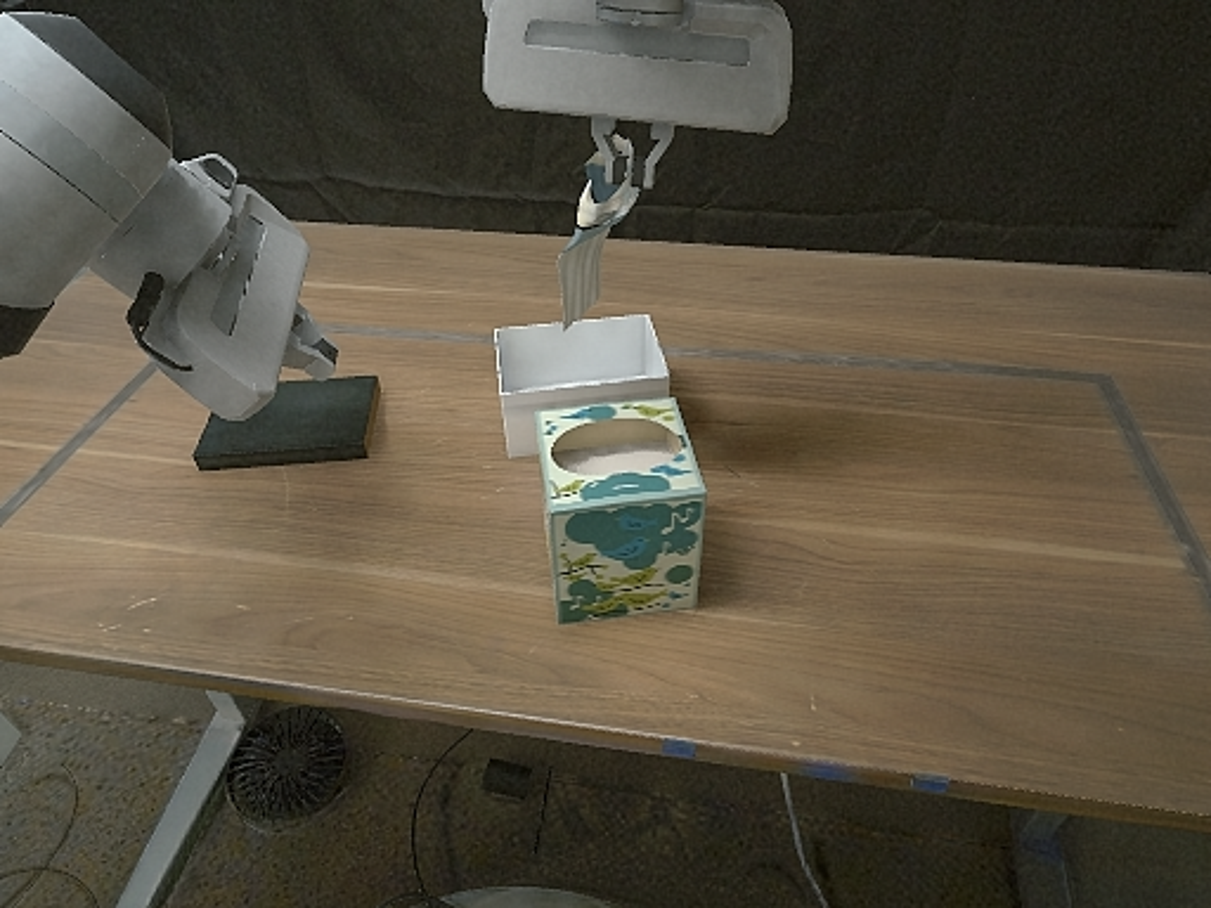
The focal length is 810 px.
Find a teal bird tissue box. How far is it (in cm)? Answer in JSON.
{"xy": [611, 530], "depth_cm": 57.3}
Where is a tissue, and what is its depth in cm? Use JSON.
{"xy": [585, 273], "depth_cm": 64.3}
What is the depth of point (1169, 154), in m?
0.95
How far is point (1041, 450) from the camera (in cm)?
78.0
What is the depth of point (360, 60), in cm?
101.6
